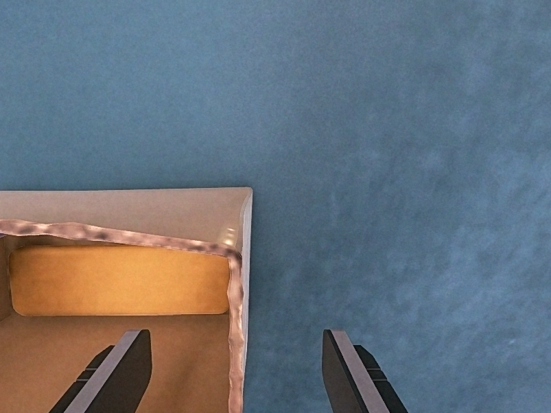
At what distance from the camera does pixel (x=462, y=334) appear? Use millimetres. About 272mm
Identify the one closer to the camera: pixel (x=198, y=394) or pixel (x=20, y=117). Pixel (x=198, y=394)
Need depth of pixel (x=294, y=260) from the camera. Use millimetres. About 245mm
Pixel (x=368, y=299) and pixel (x=313, y=43): which of them is farther from the lens? Pixel (x=368, y=299)
